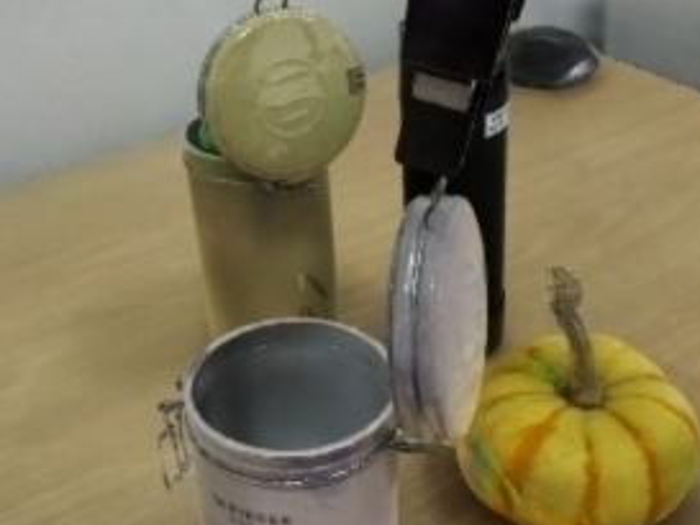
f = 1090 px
> Need to know if the olive yellow canister at 283,121 is further from the camera than point 578,52. Reply YES or NO.
NO.
> How far does the white canister at 288,398 lie from the point of view of this shot?
51.0 centimeters.
> What's the depth to point 196,137?
69.3 centimeters.
